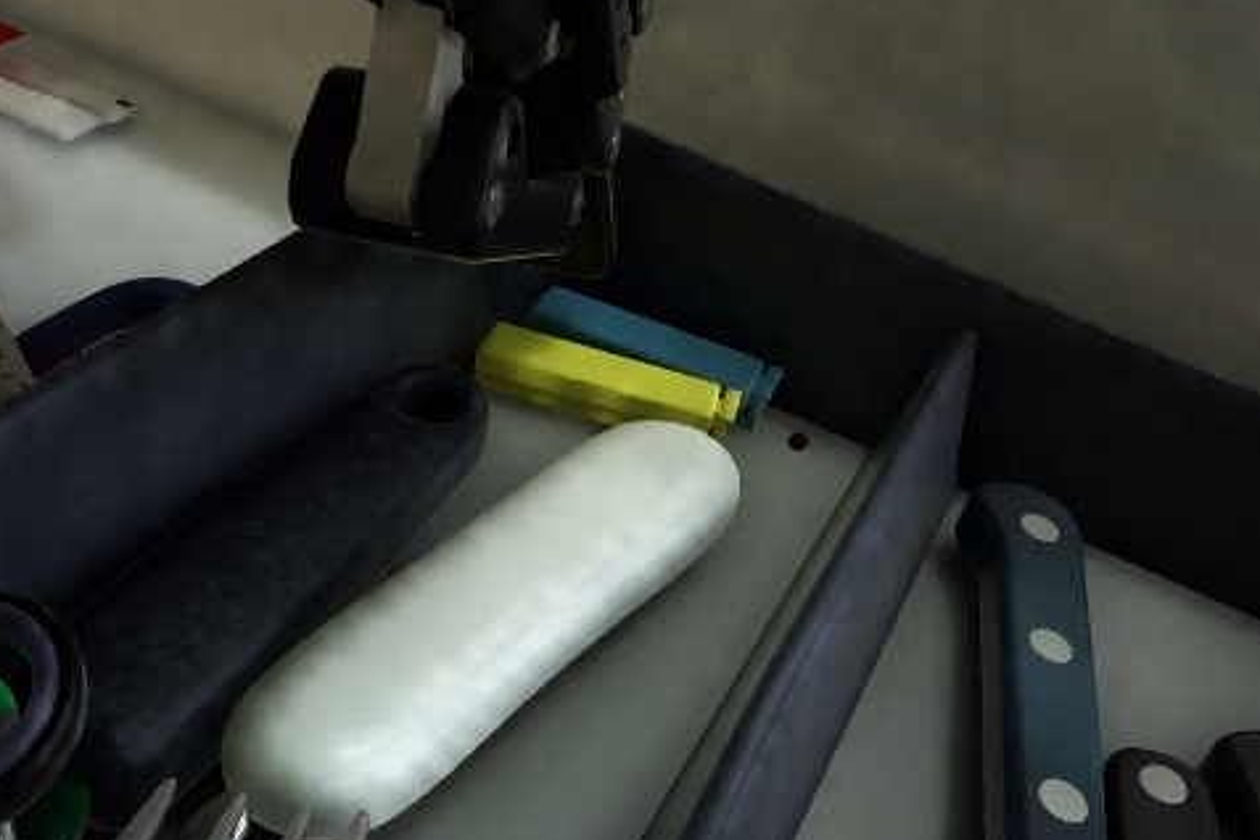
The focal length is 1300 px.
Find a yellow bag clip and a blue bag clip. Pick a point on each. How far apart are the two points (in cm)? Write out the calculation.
Yellow bag clip: at (505, 352), depth: about 27.2 cm
Blue bag clip: at (608, 331), depth: about 28.6 cm
Gap in the image plane: about 2.1 cm
Depth gap = 28.6 - 27.2 = 1.4 cm
Straight-line distance = sqrt(gap in the image plane^2 + depth gap^2) = sqrt(2.1^2 + 1.4^2) = 2.5 cm
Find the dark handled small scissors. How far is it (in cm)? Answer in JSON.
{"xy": [25, 751], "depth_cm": 14.3}
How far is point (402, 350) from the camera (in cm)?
26.2
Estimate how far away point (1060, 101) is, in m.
0.277
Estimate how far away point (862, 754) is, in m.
0.219
